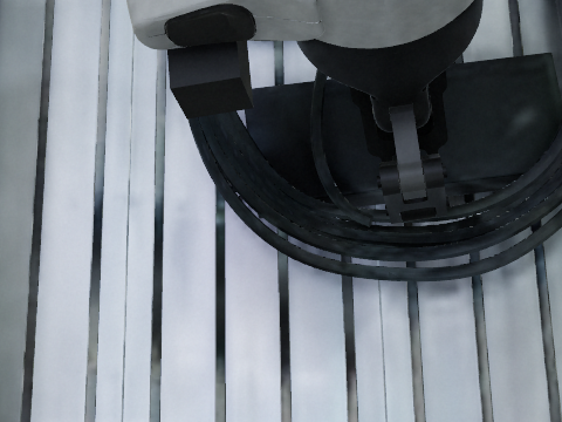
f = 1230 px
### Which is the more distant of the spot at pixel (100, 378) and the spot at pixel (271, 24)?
Between the spot at pixel (100, 378) and the spot at pixel (271, 24), the object deeper in the scene is the spot at pixel (100, 378).

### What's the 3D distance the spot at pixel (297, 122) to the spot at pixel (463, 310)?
The actual distance between the spot at pixel (297, 122) and the spot at pixel (463, 310) is close to 11.8 cm.

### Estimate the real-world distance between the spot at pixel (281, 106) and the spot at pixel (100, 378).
As the crow flies, the spot at pixel (281, 106) to the spot at pixel (100, 378) is 15.4 cm.

